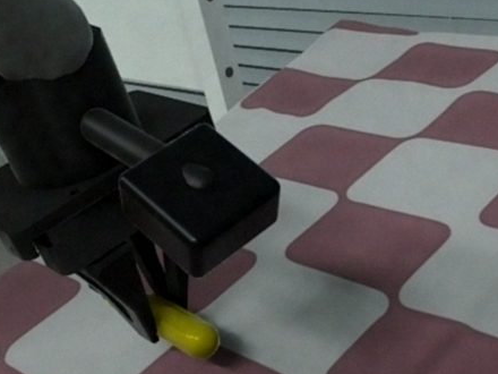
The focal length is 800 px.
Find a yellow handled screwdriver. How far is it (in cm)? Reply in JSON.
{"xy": [188, 333], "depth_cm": 36.8}
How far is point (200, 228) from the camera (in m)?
0.262
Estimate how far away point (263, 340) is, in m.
0.408
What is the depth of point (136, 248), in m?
0.391
